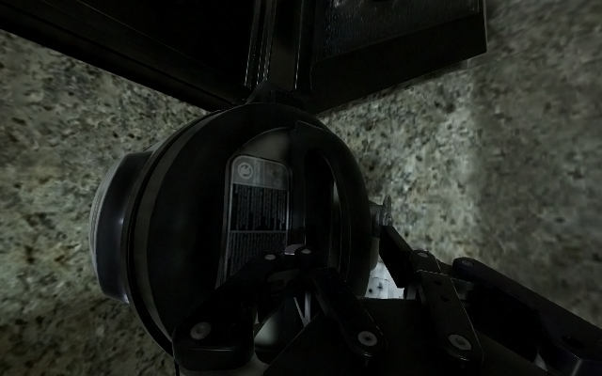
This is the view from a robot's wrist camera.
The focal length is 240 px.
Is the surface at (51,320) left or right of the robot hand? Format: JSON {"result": "left"}
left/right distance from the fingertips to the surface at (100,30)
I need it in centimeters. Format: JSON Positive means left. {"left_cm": 23.9}
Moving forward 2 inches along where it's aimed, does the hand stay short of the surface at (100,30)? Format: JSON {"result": true}
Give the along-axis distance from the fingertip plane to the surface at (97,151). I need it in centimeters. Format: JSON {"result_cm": 13.8}
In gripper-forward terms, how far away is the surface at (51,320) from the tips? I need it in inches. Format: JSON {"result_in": 2.4}
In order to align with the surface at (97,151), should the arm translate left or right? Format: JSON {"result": "left"}
